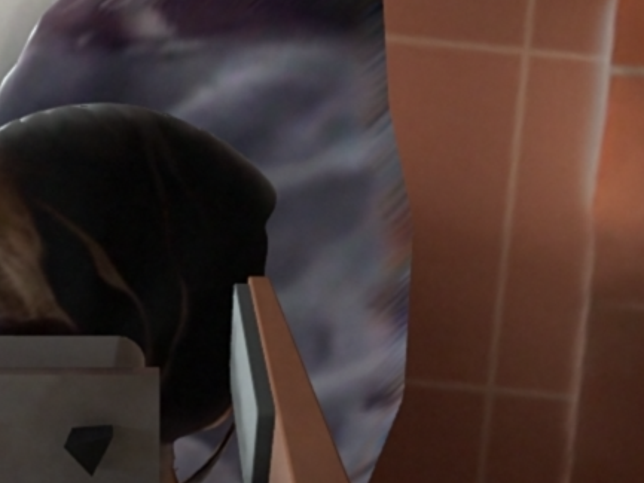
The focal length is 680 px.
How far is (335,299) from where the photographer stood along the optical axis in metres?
0.208

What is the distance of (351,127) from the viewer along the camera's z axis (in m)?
0.208

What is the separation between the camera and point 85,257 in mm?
132

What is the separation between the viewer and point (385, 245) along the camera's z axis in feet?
0.714

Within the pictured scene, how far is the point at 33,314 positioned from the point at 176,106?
0.255 feet

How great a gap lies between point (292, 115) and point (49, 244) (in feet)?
0.288

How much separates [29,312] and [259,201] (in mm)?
58

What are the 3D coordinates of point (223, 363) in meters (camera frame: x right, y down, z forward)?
(-0.022, 0.026, 0.151)

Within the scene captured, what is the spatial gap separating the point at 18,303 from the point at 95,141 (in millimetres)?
39

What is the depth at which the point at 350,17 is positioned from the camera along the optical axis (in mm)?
205

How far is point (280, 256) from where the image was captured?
0.651ft

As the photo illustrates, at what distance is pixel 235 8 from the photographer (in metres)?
0.196

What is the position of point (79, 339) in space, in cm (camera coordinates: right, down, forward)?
(-2.5, 1.0, 6.9)

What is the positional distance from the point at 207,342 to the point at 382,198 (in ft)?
0.292

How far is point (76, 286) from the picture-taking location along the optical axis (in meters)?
0.132

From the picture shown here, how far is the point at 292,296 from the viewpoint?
0.660ft

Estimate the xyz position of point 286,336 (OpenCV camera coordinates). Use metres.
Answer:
(-0.007, 0.017, 0.128)

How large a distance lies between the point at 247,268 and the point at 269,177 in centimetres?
5.2
